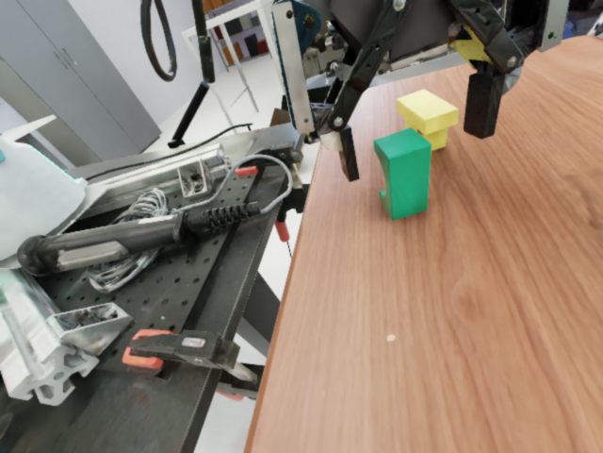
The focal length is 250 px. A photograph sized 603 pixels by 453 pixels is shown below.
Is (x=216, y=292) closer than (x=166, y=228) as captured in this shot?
Yes

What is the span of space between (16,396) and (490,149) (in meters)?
0.43

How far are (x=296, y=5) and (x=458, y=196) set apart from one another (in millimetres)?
175

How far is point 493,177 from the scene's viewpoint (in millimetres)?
206

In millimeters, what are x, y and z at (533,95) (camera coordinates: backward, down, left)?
(-267, -139, -247)

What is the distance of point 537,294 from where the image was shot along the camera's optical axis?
0.14m

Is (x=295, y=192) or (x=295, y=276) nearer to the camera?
(x=295, y=276)

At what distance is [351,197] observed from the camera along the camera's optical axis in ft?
0.79

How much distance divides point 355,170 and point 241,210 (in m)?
0.17

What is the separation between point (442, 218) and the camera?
19.4cm

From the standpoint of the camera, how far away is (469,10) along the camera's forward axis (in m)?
0.12

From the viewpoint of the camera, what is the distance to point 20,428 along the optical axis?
21.7 cm

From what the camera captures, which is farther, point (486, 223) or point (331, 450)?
point (486, 223)

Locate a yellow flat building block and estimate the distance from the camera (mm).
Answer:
(426, 107), 227 mm

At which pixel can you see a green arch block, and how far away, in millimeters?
(392, 150), 170 millimeters

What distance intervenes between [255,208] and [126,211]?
18.5 centimetres

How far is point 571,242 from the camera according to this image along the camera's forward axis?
154 mm

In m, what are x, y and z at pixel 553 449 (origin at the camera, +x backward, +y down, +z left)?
(-0.101, 0.090, -0.101)

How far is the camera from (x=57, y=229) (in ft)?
1.11
